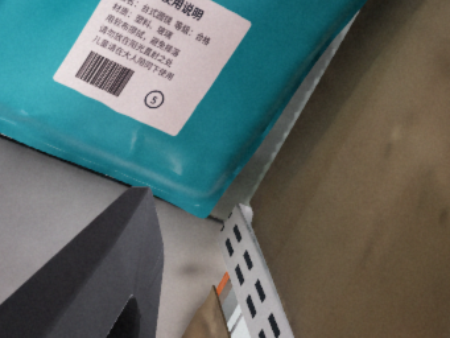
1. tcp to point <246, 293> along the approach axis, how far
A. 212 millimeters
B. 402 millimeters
A
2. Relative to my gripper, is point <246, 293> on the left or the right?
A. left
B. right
A
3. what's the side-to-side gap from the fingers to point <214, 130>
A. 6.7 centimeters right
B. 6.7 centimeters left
B
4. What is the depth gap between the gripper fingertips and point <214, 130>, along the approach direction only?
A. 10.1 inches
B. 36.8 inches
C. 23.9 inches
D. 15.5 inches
A
